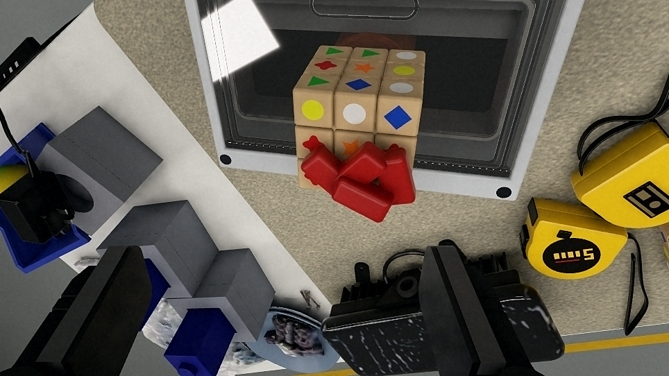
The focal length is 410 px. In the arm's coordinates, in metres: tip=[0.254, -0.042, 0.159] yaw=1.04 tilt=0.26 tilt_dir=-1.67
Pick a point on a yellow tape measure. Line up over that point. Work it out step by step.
Yellow tape measure: pixel (572, 231)
Where the gripper would land: (335, 127)
Error right in the image ≈ 0.169 m
Error up in the image ≈ -0.137 m
Image right, in the arm's axes = (cos(yaw), sin(yaw)) = (cos(1.04), sin(1.04)) = (0.506, 0.862)
Image up, in the arm's axes = (-sin(yaw), cos(yaw)) = (-0.862, 0.506)
Move = error right · image right + error up · image up = 0.169 · (0.506, 0.862) + (-0.137) · (-0.862, 0.506) = (0.204, 0.076) m
Target = tip + move = (0.254, -0.042) + (0.204, 0.076) = (0.458, 0.034) m
Distance to move = √(0.204² + 0.076²) = 0.218 m
Lined up before moving (within 0.02 m)? 0.218 ≥ 0.02, so no
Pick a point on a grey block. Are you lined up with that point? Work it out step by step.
Grey block: pixel (250, 306)
Where the gripper would land: (335, 127)
Error right in the image ≈ -0.129 m
Error up in the image ≈ -0.365 m
Image right, in the arm's axes = (cos(yaw), sin(yaw)) = (cos(1.04), sin(1.04)) = (0.506, 0.862)
Image up, in the arm's axes = (-sin(yaw), cos(yaw)) = (-0.862, 0.506)
Move = error right · image right + error up · image up = -0.129 · (0.506, 0.862) + (-0.365) · (-0.862, 0.506) = (0.249, -0.296) m
Target = tip + move = (0.254, -0.042) + (0.249, -0.296) = (0.503, -0.338) m
Distance to move = √(0.249² + (-0.296)²) = 0.387 m
Lined up (within 0.02 m)? 0.387 ≥ 0.02, so no
